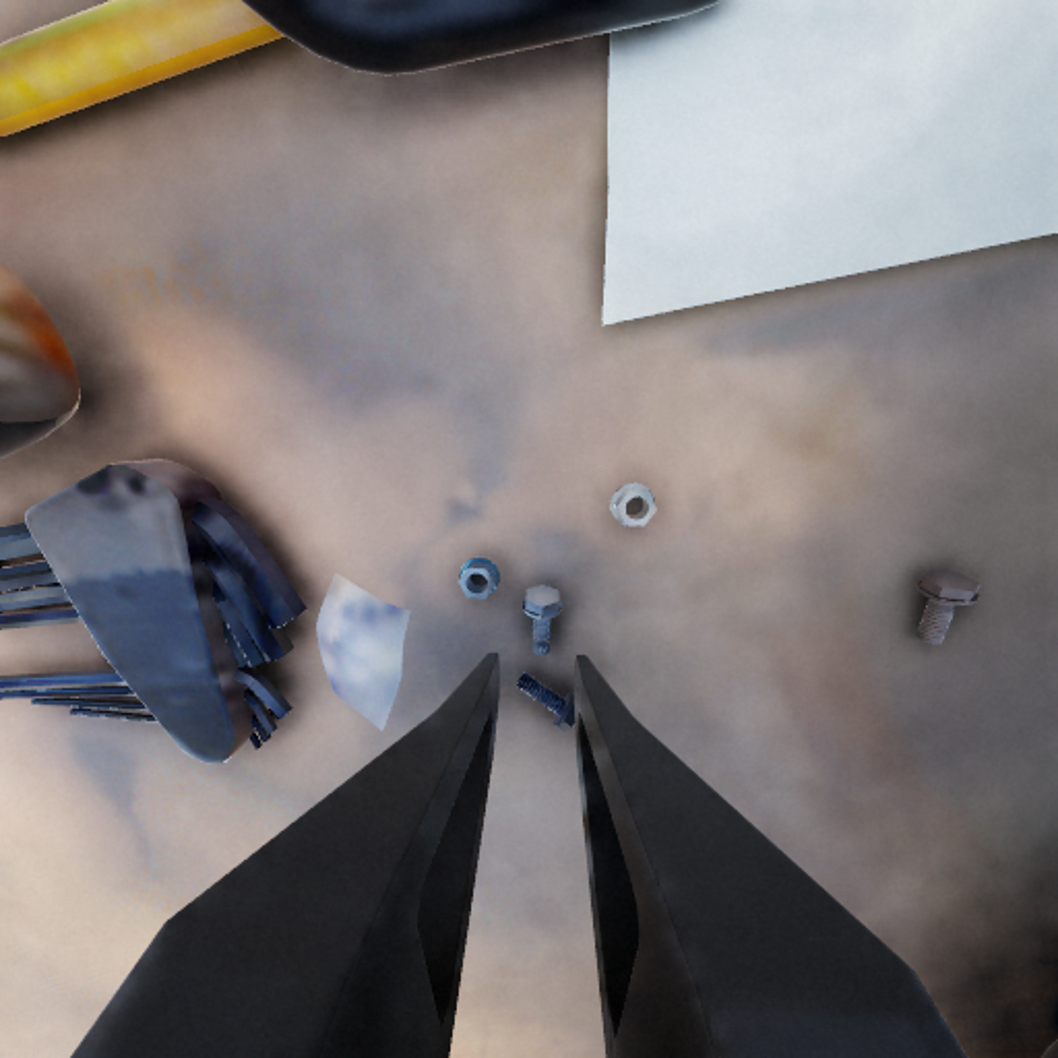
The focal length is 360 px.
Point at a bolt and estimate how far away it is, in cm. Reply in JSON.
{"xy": [542, 610], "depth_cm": 10.6}
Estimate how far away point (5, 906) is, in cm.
16.8
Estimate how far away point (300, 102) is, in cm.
8.8
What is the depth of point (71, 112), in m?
0.091
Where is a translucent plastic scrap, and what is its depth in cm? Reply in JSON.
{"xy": [360, 616], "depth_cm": 11.6}
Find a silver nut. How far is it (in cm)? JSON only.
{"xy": [631, 488], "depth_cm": 10.6}
